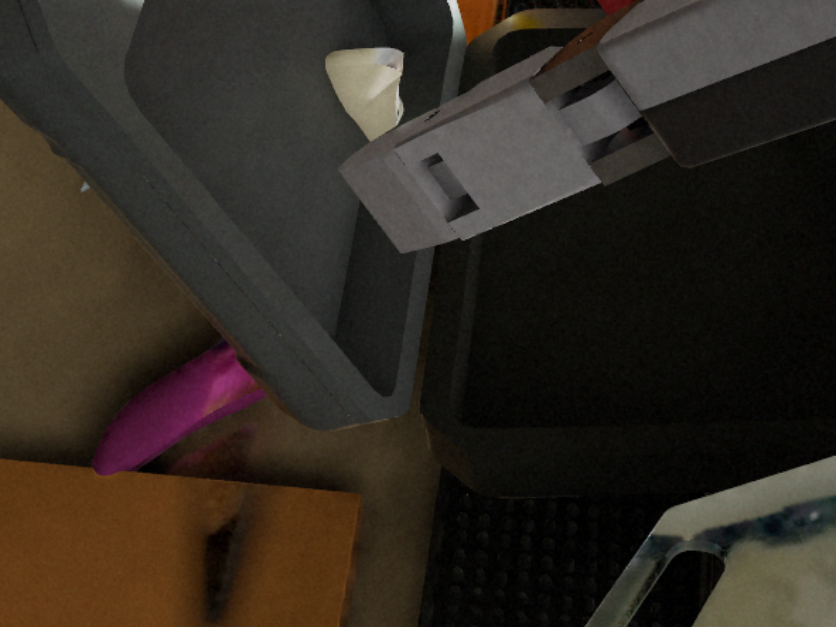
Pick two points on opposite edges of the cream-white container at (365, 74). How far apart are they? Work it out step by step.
Physical span ≈ 2.9 cm
Edge pixels: (336, 94), (398, 94)
Span in pixels = 398 − 336 = 62 px
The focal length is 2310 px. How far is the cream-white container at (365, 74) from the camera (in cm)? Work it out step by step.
Distance from the camera = focal length × physical span / span in pixels = 2310 × 2.9 / 62 = 108.0 cm
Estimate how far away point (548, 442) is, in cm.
91.2
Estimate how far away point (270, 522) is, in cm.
97.5
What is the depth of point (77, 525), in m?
0.983
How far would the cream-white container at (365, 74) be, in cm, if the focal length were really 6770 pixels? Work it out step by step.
Distance from the camera = focal length × physical span / span in pixels = 6770 × 2.9 / 62 = 316.7 cm
